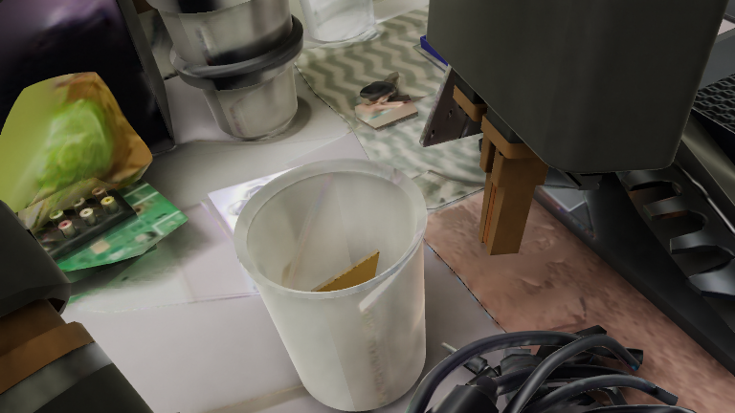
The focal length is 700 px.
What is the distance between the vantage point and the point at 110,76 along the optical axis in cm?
47.1

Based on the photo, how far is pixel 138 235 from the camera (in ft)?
1.36

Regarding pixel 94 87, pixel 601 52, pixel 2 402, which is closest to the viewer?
pixel 2 402

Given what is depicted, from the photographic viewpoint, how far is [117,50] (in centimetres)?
46.2

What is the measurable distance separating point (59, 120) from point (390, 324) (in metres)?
0.24

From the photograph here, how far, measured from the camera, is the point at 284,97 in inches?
19.79

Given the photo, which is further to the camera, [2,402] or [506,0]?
[506,0]

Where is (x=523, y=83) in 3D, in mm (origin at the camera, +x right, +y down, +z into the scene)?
(50, -40, 226)

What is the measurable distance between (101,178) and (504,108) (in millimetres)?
286

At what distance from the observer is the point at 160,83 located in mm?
554

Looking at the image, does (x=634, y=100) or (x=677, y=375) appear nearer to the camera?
(x=634, y=100)

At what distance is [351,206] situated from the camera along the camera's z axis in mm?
335

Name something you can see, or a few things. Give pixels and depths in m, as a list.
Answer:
- plastic cup [348,338]: 0.289 m
- green circuit board [97,226]: 0.416 m

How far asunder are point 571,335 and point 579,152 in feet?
0.44

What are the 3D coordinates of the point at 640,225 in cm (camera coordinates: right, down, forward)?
(14.7, 1.0, 37.9)

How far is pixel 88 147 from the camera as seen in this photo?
41.8cm

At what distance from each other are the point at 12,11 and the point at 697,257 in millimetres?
406

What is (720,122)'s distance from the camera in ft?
1.23
